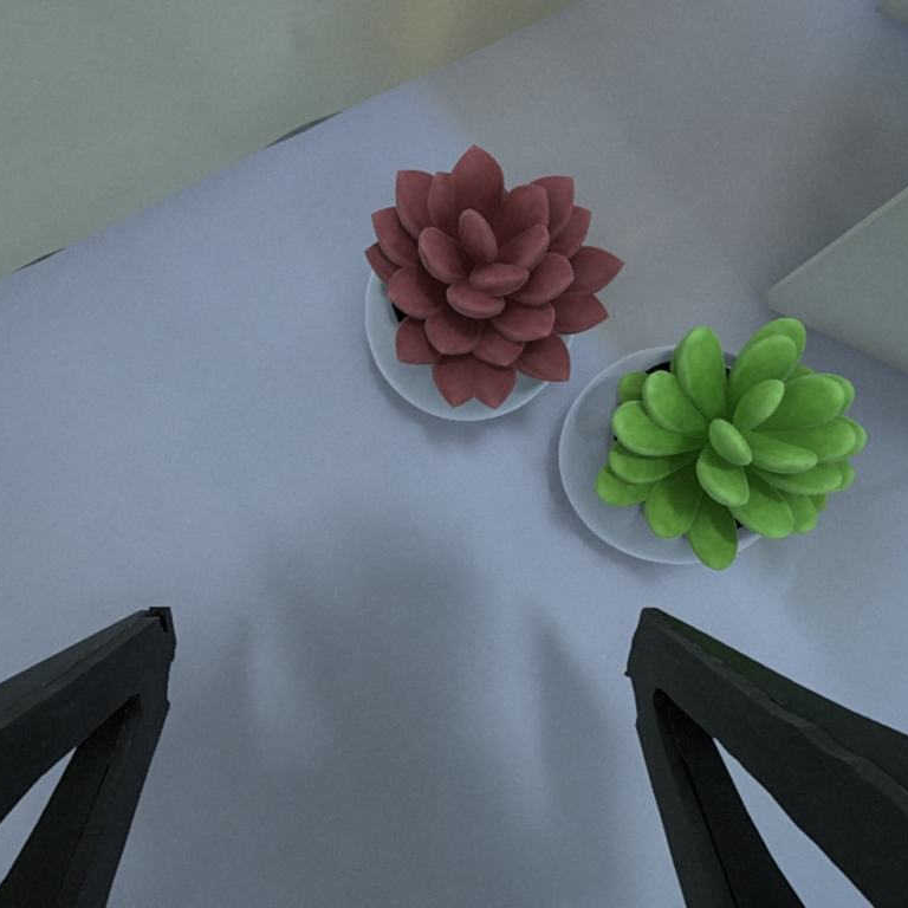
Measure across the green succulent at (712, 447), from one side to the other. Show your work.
Real size ~ 5.6 cm
Endpoints: (668, 346), (754, 541)
Size in the image = sqrt((754 - 668)**2 + (541 - 346)**2) = 213 px
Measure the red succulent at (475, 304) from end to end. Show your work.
Real size ~ 6.3 cm
Endpoints: (438, 415), (517, 185)
Size in the image = sqrt((517 - 438)**2 + (415 - 185)**2) = 243 px
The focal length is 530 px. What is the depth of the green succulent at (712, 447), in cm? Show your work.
Distance = focal length * real size / size in the image = 530 * 5.6 / 213 = 13.9 cm
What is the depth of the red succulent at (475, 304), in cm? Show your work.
Distance = focal length * real size / size in the image = 530 * 6.3 / 243 = 13.7 cm
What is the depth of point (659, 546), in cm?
14.2
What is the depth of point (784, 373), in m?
0.12
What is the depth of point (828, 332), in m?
0.19
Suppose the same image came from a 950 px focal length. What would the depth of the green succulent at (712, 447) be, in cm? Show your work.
Distance = focal length * real size / size in the image = 950 * 5.6 / 213 = 25.0 cm
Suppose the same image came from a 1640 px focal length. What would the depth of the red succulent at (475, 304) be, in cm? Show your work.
Distance = focal length * real size / size in the image = 1640 * 6.3 / 243 = 42.5 cm
